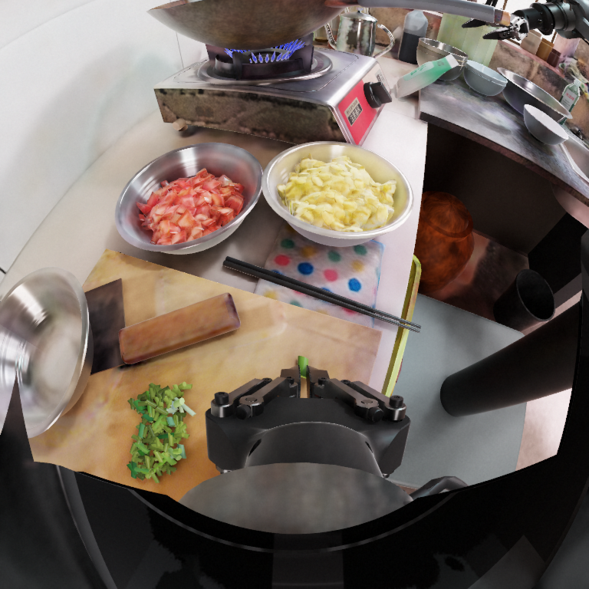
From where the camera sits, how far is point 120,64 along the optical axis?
36.3cm

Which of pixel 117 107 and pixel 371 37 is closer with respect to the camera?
pixel 117 107

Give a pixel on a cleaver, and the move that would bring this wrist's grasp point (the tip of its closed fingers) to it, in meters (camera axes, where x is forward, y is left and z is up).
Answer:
(108, 347), offset (0.002, 0.185, 0.010)

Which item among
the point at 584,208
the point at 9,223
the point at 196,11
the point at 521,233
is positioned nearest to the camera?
the point at 196,11

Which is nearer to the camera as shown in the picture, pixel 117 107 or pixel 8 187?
pixel 8 187

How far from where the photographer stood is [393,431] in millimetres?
107

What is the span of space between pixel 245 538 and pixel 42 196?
57.7cm

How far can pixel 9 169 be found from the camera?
263 mm

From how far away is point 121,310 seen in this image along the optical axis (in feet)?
0.832

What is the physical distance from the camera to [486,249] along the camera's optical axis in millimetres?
1269

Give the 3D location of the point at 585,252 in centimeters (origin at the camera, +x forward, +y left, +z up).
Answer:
(1.2, -1.9, 0.3)

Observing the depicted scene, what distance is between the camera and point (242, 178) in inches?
13.81

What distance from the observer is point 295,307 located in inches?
10.24

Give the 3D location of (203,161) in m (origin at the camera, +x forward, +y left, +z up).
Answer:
(0.359, 0.125, 0.184)

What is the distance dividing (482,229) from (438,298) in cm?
56.3

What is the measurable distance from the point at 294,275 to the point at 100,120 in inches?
19.39

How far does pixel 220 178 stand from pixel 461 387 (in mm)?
674

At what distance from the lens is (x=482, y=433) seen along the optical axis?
2.109 ft
